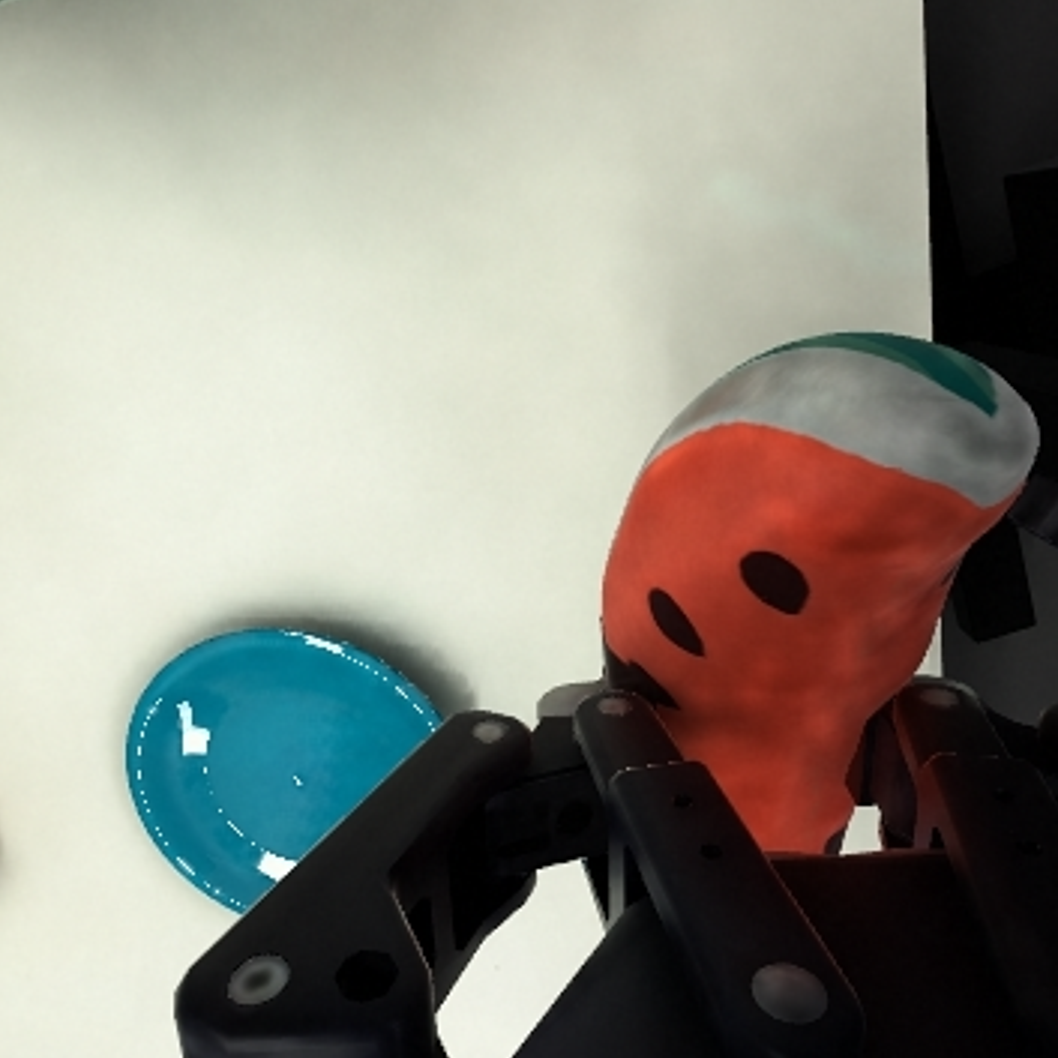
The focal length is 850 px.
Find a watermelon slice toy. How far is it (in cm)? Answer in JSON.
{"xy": [906, 451], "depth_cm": 8.5}
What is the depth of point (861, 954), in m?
0.082
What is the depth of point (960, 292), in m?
0.843
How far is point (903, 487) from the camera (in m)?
0.088
